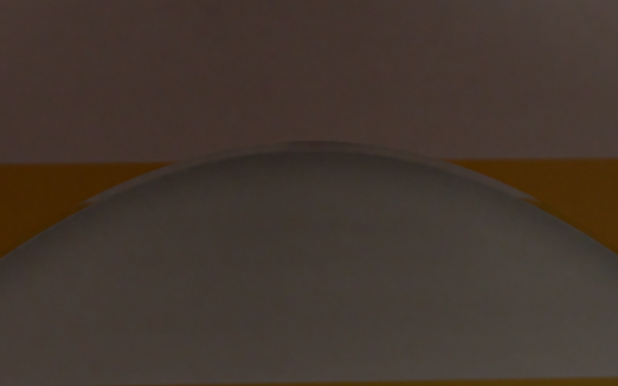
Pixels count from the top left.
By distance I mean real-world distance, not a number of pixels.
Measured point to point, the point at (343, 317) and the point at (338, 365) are 0.4 cm apart.
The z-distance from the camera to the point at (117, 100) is 2.0 cm.
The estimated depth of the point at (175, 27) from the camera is 2.5 cm.
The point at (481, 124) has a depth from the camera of 1.8 cm.
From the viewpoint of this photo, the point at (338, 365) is 3.3 cm away.
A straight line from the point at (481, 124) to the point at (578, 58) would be 1.0 cm long.
